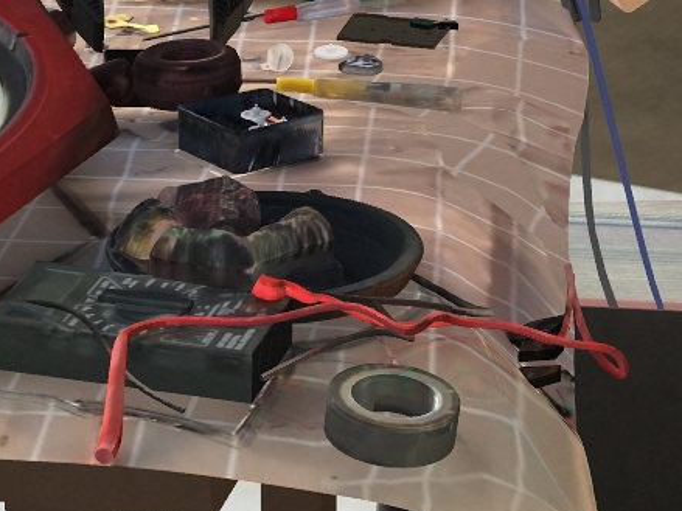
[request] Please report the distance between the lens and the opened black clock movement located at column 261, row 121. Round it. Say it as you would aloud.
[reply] one hundred seventy-two centimetres
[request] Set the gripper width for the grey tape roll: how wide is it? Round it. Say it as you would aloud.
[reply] six centimetres
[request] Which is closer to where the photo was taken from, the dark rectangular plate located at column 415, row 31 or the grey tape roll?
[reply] the grey tape roll
